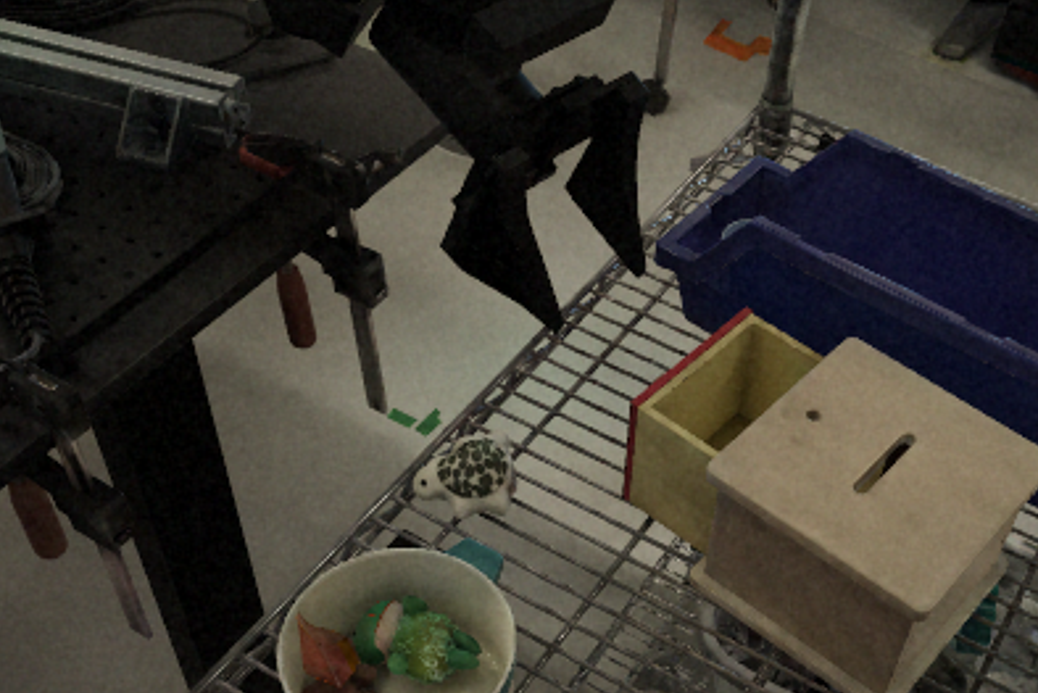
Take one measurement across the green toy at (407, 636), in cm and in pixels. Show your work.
True size ~ 7.2 cm
Endpoints: (360, 620), (479, 661)
Apparent size = sqrt((479 - 360)**2 + (661 - 620)**2) = 126 px
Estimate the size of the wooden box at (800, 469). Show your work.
True size ~ 24.6 cm
Endpoints: (664, 372), (982, 599)
Apparent size = sqrt((982 - 664)**2 + (599 - 372)**2) = 391 px
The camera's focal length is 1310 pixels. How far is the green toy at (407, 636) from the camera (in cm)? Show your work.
Depth = focal length * true size / apparent size = 1310 * 7.2 / 126 = 74.9 cm
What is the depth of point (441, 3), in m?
0.742
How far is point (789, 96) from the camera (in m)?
1.135
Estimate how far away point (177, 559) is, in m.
1.115
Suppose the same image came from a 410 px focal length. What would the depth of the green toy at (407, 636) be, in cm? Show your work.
Depth = focal length * true size / apparent size = 410 * 7.2 / 126 = 23.4 cm
